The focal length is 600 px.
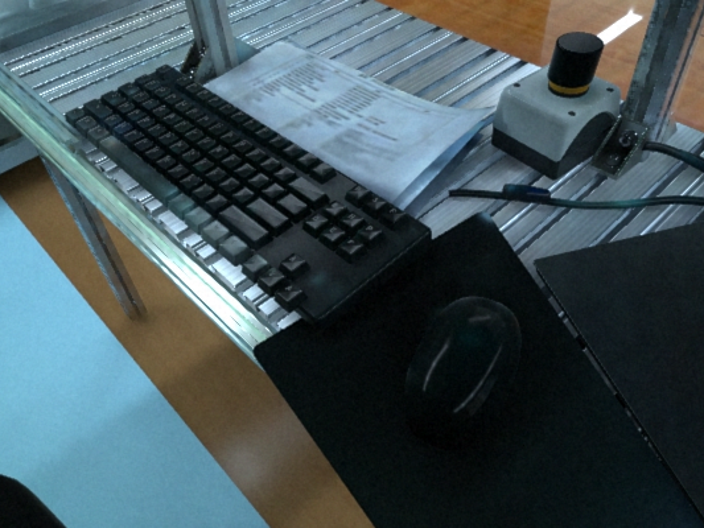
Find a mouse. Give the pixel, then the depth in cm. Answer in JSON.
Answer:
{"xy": [444, 408], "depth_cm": 32.6}

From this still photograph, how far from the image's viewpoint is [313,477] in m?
1.11

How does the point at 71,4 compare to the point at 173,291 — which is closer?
the point at 71,4

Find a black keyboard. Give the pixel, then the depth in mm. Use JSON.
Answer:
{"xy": [205, 145], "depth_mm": 521}

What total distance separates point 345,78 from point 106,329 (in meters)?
0.99

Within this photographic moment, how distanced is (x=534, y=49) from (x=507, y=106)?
0.19m

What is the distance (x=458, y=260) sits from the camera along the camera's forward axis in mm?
439

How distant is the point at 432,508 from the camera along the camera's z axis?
12.52 inches

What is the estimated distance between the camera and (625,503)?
313mm

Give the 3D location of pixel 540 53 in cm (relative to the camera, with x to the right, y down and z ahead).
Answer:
(20.1, -22.4, 64.1)

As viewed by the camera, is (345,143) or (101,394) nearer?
(345,143)

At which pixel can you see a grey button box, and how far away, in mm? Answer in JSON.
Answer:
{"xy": [562, 133], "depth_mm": 467}

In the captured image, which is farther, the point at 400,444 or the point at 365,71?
the point at 365,71

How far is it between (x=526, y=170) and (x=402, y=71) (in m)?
0.20

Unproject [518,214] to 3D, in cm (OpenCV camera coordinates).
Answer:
(13.1, -3.9, 47.4)

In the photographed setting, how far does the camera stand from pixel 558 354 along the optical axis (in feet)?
1.24

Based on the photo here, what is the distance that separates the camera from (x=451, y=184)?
0.50 meters

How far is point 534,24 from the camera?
686mm

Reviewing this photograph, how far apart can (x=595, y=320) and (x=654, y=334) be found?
0.04 m

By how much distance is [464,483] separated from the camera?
326 mm
